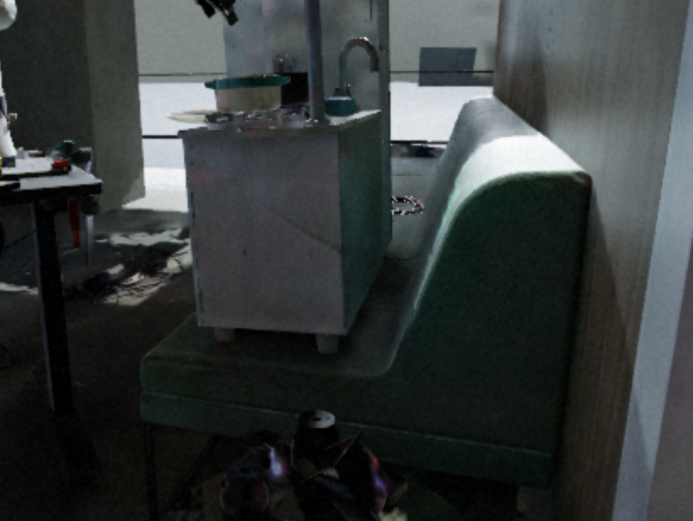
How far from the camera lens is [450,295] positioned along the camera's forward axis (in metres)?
1.03

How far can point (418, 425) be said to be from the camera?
1.10 m

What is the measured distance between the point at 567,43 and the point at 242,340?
34.38 inches

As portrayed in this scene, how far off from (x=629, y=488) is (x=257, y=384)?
24.96 inches

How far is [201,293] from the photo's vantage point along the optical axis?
118.7 cm

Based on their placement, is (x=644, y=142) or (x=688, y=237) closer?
(x=688, y=237)

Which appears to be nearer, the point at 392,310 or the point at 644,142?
the point at 644,142

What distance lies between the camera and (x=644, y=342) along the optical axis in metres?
0.67

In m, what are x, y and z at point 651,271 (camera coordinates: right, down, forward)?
(0.294, 0.009, 0.659)

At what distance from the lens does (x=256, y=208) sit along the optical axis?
1.12 meters

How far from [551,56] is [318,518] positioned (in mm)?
1155

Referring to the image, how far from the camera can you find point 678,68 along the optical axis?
0.62m

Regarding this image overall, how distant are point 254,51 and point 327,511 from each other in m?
1.42

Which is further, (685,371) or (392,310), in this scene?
(392,310)

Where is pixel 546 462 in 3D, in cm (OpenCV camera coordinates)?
(31.7, 32.7, 108.3)

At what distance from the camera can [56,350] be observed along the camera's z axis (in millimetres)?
1508

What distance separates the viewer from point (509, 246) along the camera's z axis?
3.246ft
